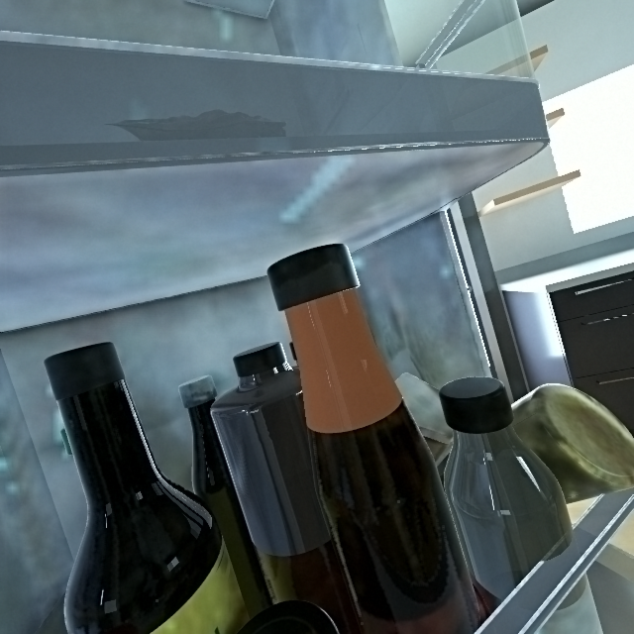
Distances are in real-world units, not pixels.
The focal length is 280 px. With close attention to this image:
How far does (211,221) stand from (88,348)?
82 mm

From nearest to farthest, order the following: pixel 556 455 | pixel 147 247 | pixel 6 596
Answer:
pixel 147 247
pixel 556 455
pixel 6 596

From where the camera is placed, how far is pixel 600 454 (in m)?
0.140

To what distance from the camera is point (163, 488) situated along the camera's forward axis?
13.9 centimetres

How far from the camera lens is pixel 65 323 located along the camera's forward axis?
212 millimetres

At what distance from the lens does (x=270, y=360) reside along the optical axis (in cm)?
16.8

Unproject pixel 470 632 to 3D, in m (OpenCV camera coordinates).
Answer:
(0.061, 0.127, 0.114)

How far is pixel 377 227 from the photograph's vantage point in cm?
22.3

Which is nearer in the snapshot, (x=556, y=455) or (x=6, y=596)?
(x=556, y=455)

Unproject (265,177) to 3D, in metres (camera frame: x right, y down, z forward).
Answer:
(-0.017, -0.046, 0.094)

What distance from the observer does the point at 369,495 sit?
0.351ft

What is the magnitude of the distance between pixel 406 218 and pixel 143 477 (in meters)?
0.233

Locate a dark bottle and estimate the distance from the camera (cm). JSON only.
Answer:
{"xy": [170, 584], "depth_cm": 11.8}

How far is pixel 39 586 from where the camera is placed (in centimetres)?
18.4

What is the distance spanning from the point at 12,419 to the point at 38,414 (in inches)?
0.51

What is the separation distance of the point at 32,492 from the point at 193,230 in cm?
22.2

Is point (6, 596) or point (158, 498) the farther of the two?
point (6, 596)

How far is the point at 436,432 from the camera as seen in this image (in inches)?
7.85
